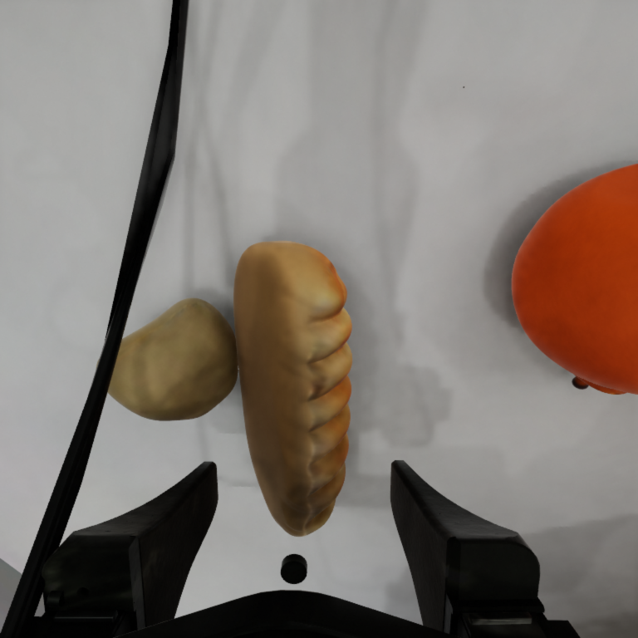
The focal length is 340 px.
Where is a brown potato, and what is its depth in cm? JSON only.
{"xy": [179, 349], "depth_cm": 14.4}
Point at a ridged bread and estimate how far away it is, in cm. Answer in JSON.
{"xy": [269, 296], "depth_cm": 12.7}
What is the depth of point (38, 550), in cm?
9.2
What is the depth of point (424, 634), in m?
0.075
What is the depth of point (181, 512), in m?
0.123
